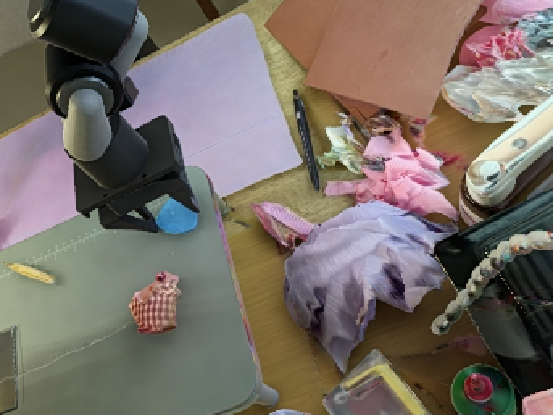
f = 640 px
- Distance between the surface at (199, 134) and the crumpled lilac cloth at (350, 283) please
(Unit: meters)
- It's about 0.302 metres.
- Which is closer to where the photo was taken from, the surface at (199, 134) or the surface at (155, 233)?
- Pretty sure it's the surface at (155, 233).
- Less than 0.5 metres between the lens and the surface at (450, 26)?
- No.
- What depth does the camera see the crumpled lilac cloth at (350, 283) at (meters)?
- It's 0.611 metres away.
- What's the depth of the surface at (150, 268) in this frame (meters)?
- Somewhere near 0.640 metres.
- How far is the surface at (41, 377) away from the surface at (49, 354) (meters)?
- I get 0.023 metres.
